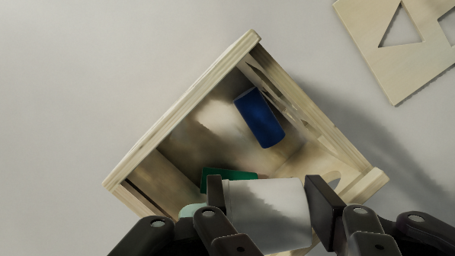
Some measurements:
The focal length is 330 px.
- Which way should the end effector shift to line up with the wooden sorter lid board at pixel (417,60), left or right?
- Looks like right.
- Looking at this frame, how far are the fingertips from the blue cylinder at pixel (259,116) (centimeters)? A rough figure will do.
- That's about 16 centimeters.
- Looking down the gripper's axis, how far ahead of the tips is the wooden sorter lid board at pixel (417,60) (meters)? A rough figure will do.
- Approx. 0.19 meters.
